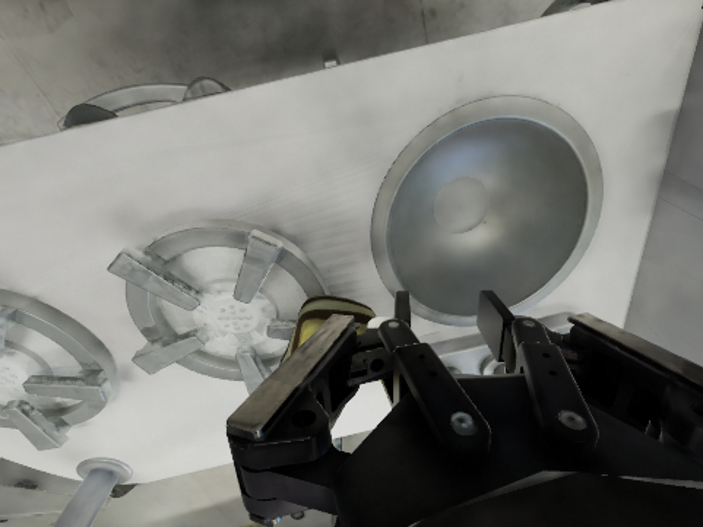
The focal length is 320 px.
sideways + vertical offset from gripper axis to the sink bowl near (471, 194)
Right by 4.1 cm / up by 4.7 cm.

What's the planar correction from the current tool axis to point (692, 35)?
Right by 14.0 cm / up by 13.8 cm.

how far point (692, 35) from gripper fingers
Roughly 20.4 cm.

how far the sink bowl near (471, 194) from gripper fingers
Roughly 13.9 cm.

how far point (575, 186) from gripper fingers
Roughly 13.9 cm.

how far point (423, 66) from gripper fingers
Roughly 12.8 cm.

